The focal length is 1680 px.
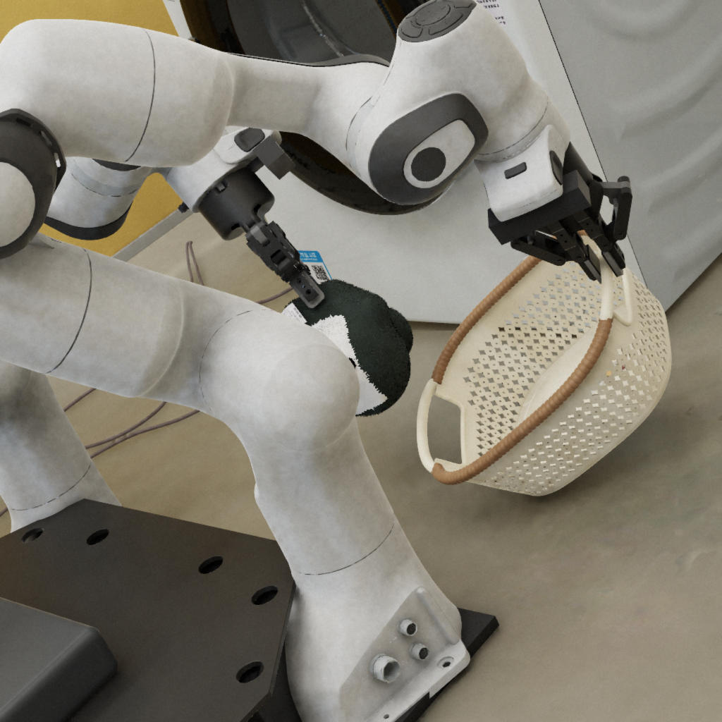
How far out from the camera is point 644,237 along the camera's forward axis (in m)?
1.956

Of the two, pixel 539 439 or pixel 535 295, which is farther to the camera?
pixel 535 295

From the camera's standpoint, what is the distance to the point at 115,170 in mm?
1783

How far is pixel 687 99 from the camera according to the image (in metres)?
1.990

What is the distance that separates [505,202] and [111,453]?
0.979m

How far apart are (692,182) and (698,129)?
2.58 inches

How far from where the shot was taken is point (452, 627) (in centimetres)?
159.4

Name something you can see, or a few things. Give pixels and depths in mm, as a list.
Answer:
- laundry basket [598,395]: 1636 mm

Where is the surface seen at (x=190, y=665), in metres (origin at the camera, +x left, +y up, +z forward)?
(0.155, -0.278, 1.532)

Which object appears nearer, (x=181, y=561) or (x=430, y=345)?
(x=181, y=561)

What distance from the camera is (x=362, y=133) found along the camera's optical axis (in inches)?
57.42

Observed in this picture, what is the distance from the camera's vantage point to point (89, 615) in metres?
1.682

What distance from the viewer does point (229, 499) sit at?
80.98 inches

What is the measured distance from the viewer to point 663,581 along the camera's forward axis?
1.580 meters

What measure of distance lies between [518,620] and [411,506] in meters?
0.285

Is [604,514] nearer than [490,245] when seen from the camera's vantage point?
Yes

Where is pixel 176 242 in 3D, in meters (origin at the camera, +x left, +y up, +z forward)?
(0.320, 0.206, 2.922)

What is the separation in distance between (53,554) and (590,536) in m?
0.581
